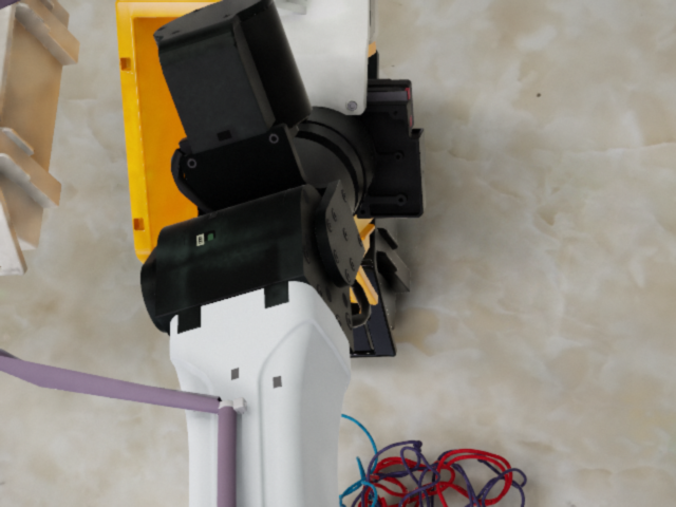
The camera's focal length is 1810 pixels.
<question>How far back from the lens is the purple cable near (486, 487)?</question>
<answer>40 inches.</answer>
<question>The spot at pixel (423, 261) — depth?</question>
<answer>45 inches.</answer>
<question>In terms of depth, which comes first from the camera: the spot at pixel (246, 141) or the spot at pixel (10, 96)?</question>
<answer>The spot at pixel (246, 141).</answer>
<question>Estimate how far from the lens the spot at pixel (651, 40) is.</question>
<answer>45 inches.</answer>
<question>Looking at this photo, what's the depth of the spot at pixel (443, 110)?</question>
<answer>46 inches.</answer>
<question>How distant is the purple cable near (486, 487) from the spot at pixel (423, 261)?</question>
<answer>7 inches.</answer>
